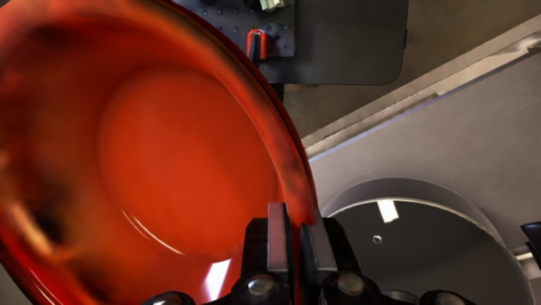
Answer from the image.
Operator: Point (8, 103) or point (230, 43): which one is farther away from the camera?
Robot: point (8, 103)
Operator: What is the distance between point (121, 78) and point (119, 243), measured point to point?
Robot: 8.9 centimeters
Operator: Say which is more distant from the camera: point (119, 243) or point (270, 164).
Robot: point (119, 243)
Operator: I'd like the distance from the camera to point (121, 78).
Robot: 15.8 centimeters
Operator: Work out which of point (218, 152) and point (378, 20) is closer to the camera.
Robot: point (218, 152)
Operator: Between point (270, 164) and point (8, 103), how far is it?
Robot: 11.4 centimeters
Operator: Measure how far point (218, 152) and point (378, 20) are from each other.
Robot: 35.4 centimeters
